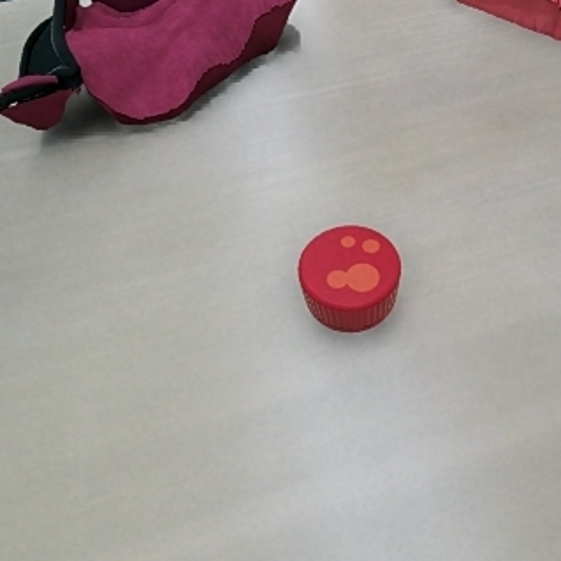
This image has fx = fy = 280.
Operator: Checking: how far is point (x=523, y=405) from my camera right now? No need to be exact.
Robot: 5 cm
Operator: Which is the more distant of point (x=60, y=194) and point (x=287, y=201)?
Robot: Point (x=60, y=194)
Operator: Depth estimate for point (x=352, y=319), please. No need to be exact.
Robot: 7 cm
